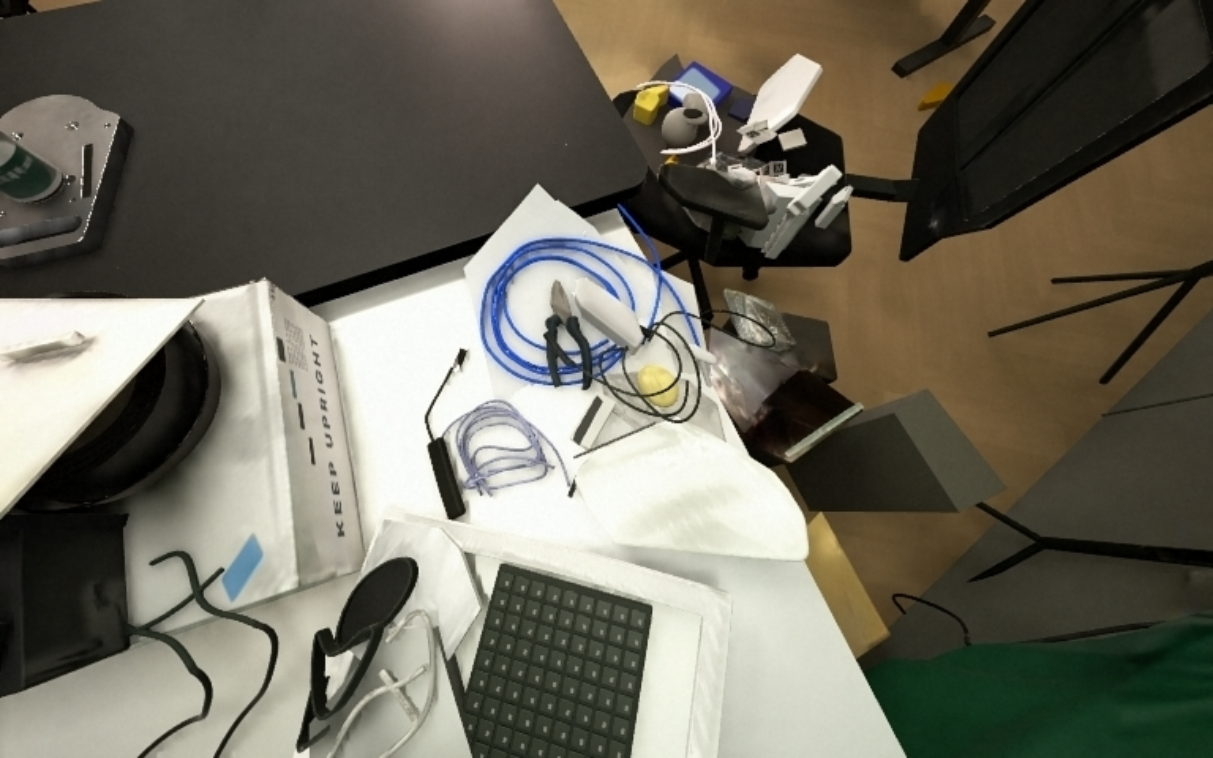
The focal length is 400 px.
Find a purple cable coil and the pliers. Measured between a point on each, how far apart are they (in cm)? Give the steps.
Purple cable coil: at (465, 460), depth: about 49.6 cm
Pliers: at (556, 297), depth: about 57.3 cm
Gap across the image: about 24.0 cm
Depth gap = 57.3 - 49.6 = 7.7 cm
Straight-line distance = sqrt(gap across the image^2 + depth gap^2) = sqrt(24.0^2 + 7.7^2) = 25.2 cm
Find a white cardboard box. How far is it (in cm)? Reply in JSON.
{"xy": [288, 472], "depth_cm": 38.5}
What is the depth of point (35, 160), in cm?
51.7
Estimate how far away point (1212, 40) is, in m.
0.492
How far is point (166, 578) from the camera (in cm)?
35.1
